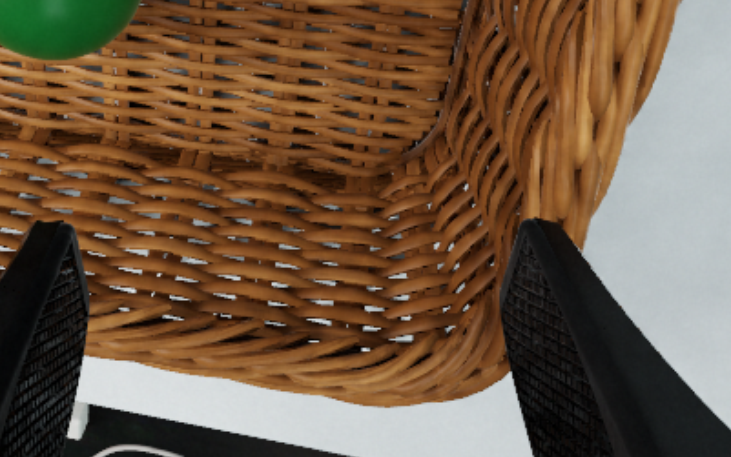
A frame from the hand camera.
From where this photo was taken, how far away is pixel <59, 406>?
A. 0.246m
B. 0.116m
B
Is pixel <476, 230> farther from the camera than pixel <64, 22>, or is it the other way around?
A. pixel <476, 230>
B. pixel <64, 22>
A
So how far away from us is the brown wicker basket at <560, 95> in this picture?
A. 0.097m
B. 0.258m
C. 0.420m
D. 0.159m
D
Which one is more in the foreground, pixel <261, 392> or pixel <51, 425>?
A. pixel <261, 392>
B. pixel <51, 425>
B
